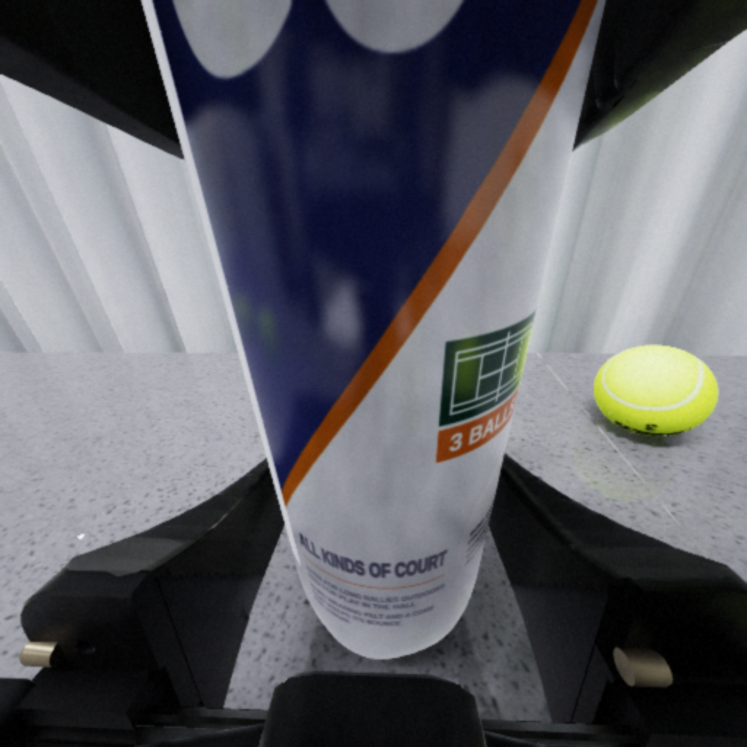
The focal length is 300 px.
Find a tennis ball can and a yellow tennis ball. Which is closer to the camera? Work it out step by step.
Tennis ball can: pixel (377, 158), depth: about 3.5 cm
Yellow tennis ball: pixel (649, 401), depth: about 19.9 cm
Depths: 3.5 < 19.9
Answer: tennis ball can
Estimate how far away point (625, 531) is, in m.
0.066
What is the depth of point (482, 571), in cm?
14.7
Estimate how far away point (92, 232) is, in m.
0.355
